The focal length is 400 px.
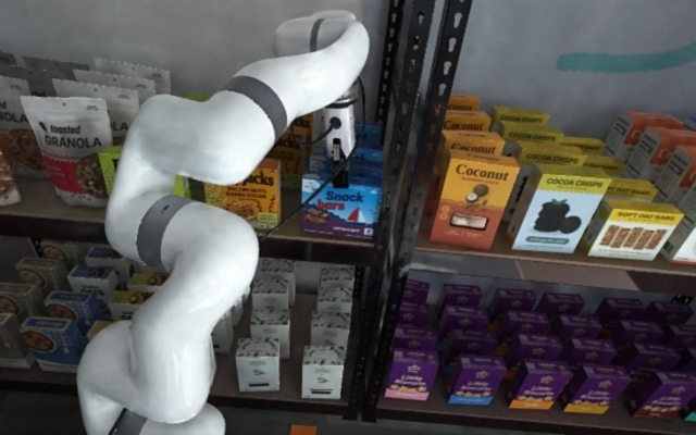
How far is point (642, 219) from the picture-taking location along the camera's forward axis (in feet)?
2.790

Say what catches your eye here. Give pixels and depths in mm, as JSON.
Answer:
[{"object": "orange box", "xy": [463, 208], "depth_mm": 845}, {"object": "soft oat bar box", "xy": [622, 232], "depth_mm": 871}, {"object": "blue porridge box", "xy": [59, 344], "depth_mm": 1178}, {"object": "purple box", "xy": [408, 371], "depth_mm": 1201}]

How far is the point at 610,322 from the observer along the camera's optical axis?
148.7 centimetres

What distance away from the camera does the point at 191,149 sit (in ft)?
1.393

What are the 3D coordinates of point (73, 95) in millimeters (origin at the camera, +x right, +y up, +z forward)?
(-606, 270, 892)

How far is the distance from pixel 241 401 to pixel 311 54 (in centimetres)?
112.6

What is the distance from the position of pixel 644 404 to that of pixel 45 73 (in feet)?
6.248

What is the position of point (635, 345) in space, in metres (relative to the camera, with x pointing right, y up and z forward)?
(0.927, -0.412, 1.303)

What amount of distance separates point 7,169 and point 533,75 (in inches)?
51.21

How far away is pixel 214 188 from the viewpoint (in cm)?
83.2

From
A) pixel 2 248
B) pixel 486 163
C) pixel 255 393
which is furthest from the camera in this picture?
pixel 2 248

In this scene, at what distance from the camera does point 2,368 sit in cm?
125.5

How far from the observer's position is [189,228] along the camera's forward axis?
1.407 ft

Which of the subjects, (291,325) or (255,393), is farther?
(291,325)

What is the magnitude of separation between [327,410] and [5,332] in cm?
96.9

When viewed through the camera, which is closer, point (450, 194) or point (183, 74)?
point (450, 194)

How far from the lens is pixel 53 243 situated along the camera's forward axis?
4.713 feet

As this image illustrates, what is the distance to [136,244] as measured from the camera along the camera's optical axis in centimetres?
44.3
